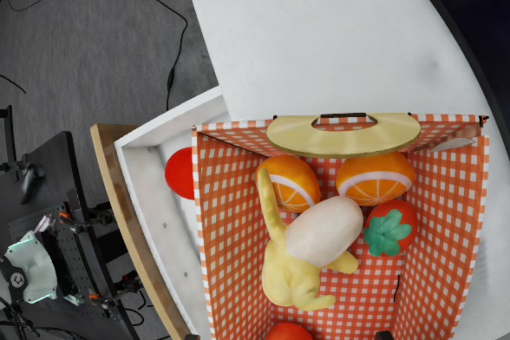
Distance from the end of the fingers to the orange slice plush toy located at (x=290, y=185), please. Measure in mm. 103
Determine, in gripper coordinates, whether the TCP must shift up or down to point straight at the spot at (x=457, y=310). down
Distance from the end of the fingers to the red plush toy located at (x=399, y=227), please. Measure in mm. 113
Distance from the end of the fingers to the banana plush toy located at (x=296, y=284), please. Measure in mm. 64
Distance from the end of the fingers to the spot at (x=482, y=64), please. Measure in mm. 265
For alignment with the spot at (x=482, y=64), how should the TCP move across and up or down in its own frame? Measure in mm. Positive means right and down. (183, -167)
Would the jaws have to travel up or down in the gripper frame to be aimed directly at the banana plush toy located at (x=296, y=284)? down
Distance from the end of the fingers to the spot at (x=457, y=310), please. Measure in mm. 116
